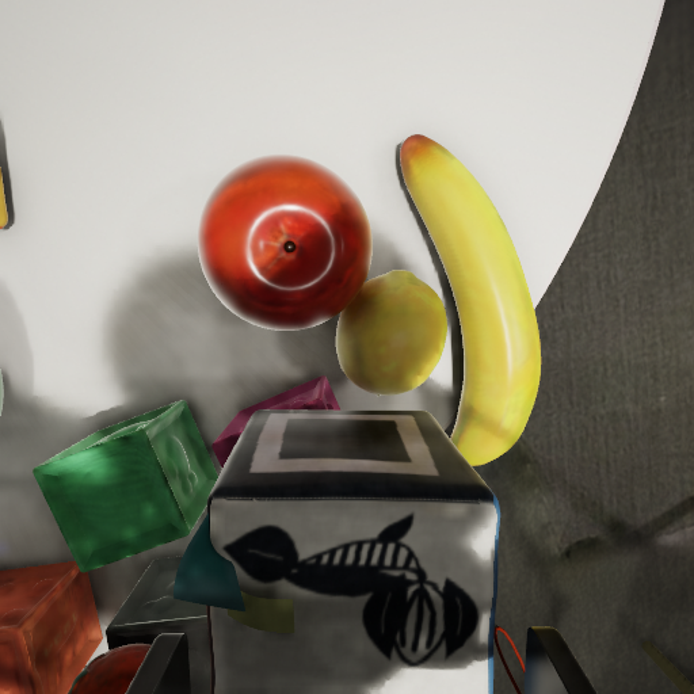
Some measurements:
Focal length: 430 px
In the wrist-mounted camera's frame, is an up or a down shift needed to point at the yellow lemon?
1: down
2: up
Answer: 2
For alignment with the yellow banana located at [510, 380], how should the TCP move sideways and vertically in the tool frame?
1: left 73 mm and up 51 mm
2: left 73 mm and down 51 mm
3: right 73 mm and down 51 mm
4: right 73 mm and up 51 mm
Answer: 4
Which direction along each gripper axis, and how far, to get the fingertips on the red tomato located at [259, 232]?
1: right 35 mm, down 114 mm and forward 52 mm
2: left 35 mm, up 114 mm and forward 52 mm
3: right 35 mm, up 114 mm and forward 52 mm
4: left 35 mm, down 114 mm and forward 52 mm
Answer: 2
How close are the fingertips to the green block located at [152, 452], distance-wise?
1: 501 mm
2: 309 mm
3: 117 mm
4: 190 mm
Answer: 3
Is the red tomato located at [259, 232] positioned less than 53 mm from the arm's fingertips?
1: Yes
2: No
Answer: 2
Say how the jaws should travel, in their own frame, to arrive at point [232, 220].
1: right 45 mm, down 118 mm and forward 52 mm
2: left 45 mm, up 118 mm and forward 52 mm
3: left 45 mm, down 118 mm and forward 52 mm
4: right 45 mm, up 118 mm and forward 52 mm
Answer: 2
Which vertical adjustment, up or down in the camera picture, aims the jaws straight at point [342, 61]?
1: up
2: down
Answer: 1
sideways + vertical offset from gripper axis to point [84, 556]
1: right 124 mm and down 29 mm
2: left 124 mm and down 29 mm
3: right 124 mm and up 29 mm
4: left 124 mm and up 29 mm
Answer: 2
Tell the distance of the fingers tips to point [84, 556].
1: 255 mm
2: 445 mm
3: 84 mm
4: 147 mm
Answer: 4
